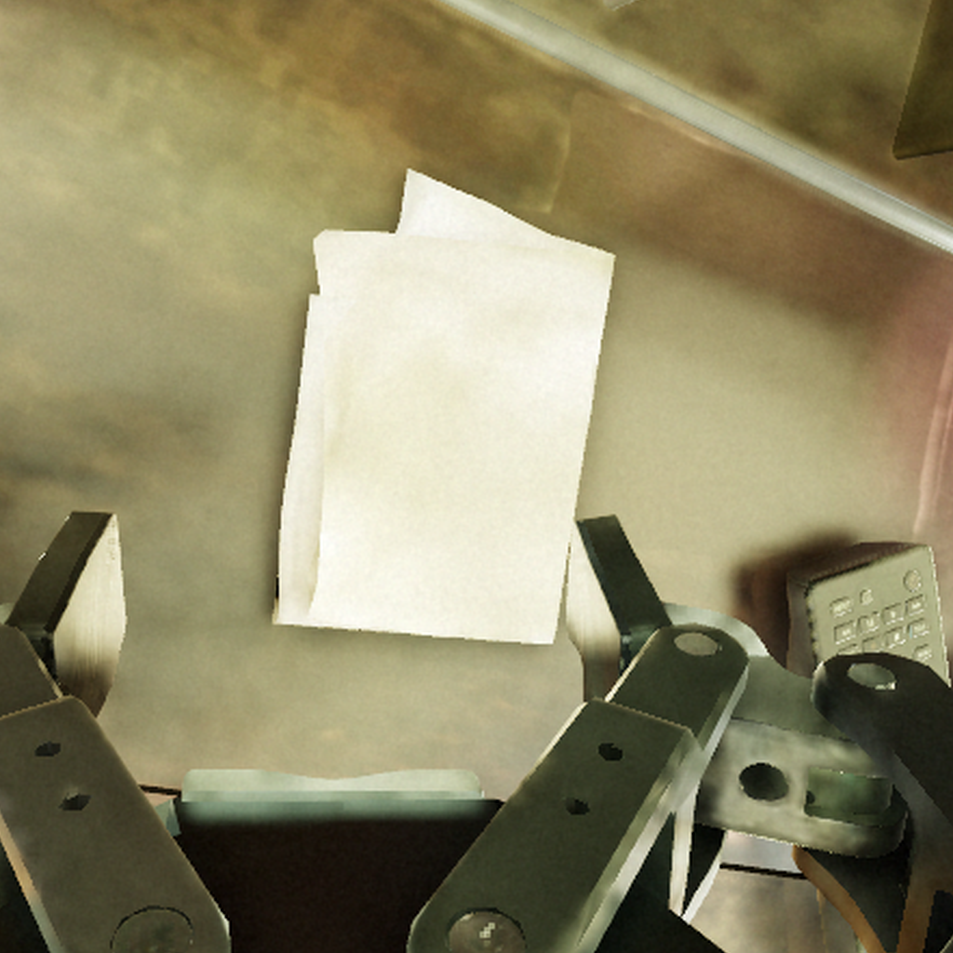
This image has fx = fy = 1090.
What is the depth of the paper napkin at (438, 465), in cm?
29.6
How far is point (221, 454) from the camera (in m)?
0.28
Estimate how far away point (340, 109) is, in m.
0.29
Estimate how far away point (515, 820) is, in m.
0.10
